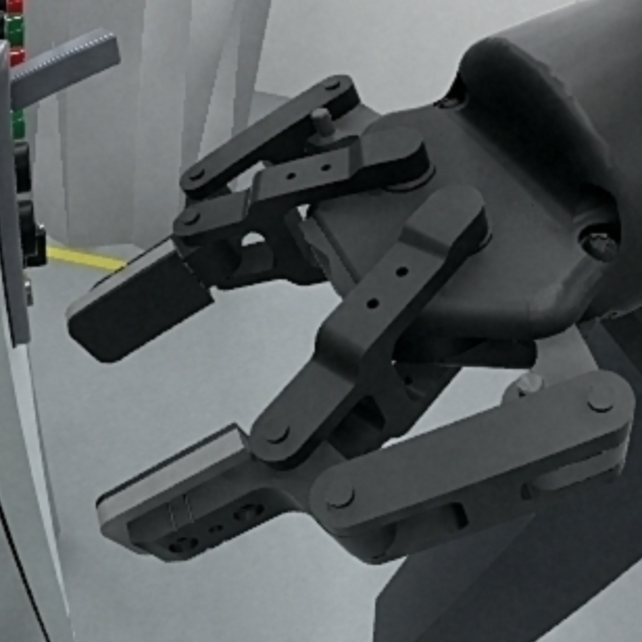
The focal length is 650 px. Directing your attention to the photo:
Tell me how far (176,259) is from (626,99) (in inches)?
4.47

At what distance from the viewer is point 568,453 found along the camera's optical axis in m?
0.10

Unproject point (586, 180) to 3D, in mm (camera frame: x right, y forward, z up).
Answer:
(52, 120, 29)

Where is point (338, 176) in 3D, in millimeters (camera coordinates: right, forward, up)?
(4, 150, 34)

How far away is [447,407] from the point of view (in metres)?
1.98

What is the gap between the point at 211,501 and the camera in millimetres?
122

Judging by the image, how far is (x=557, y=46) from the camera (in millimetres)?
122

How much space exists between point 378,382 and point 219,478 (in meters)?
0.04

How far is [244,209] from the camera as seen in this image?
163mm

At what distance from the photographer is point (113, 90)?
5.883ft

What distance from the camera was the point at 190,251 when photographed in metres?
0.17

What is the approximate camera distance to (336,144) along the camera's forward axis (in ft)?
0.59

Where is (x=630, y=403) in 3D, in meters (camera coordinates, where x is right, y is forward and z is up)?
(0.052, 0.100, -0.012)

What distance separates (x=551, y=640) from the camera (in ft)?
4.74
